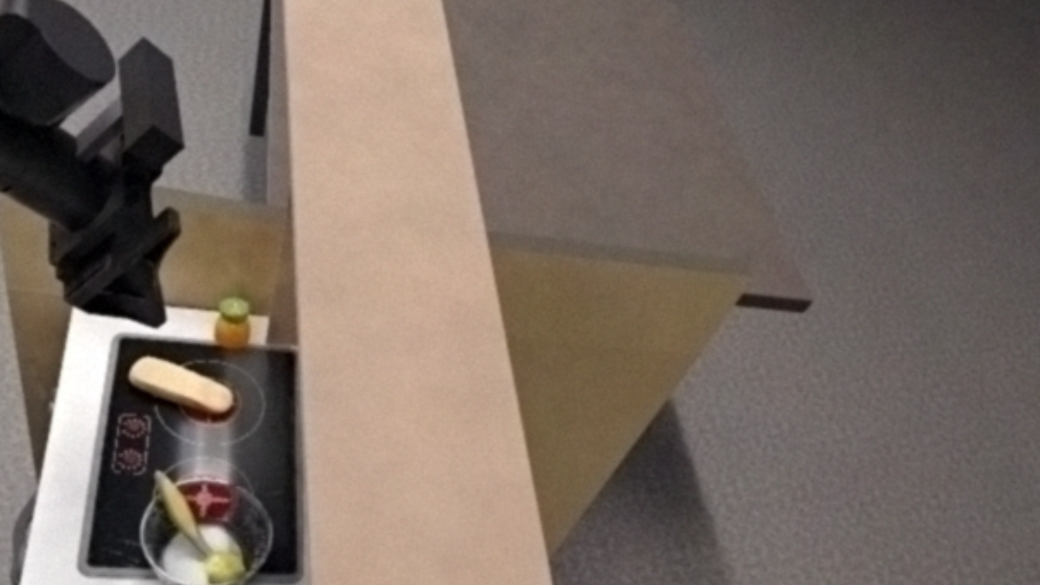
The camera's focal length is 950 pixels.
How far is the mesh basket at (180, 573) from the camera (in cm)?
83.5
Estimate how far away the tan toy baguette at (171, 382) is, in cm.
92.3
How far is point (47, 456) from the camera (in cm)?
87.9
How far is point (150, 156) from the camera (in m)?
0.58
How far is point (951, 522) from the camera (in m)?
2.00
